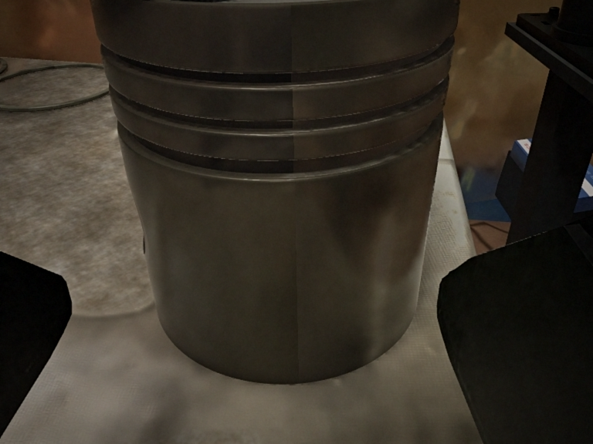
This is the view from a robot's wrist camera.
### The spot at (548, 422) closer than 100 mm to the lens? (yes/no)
Yes

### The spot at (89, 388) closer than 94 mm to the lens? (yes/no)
No

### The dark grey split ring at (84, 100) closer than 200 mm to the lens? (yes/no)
No

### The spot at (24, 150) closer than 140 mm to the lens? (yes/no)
No

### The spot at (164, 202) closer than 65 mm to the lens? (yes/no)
No

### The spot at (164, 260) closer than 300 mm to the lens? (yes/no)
Yes

